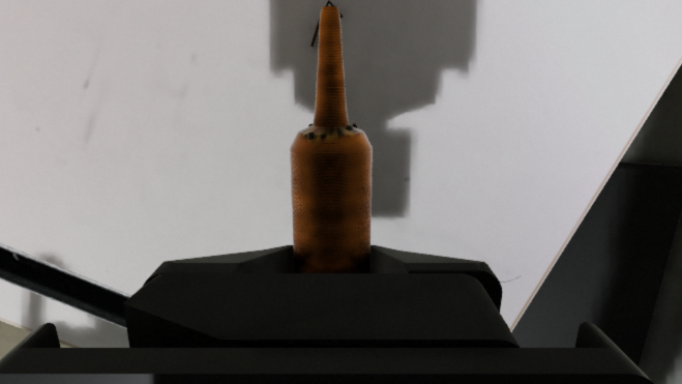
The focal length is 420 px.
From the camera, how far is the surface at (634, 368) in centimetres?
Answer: 6.1
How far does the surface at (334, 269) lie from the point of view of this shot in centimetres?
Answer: 14.4
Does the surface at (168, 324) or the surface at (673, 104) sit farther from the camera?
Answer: surface at (673, 104)
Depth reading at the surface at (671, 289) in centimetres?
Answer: 34.0
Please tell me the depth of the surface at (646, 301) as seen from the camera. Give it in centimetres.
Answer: 33.5
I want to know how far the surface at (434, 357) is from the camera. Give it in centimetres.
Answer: 6.3
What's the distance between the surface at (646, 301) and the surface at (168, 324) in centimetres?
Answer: 38.5
